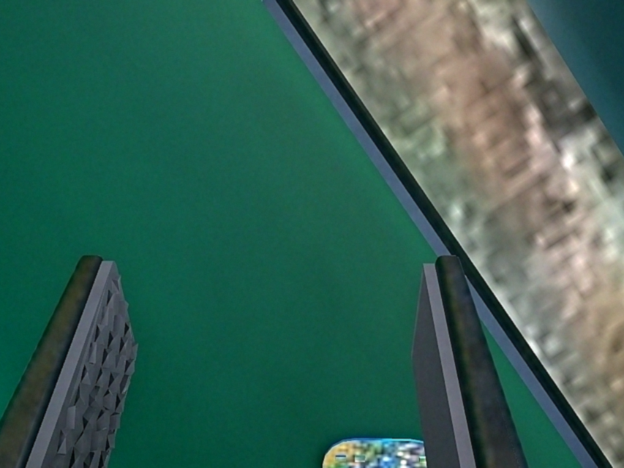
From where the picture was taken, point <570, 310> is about 19.9cm away.
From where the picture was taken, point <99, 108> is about 19.5cm away.
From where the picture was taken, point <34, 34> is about 19.1cm away.
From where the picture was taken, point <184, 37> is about 19.1cm away.
